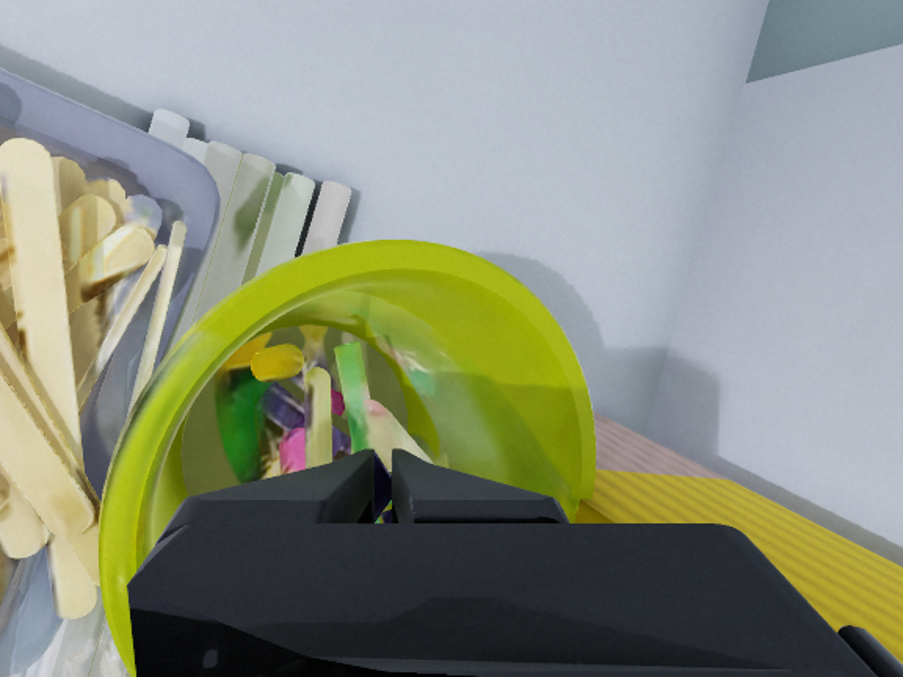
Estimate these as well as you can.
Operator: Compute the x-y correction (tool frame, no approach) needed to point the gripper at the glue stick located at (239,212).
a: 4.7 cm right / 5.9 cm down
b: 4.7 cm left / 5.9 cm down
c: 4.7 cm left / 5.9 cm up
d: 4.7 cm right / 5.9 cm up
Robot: c
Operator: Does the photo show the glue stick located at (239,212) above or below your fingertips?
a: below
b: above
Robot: b
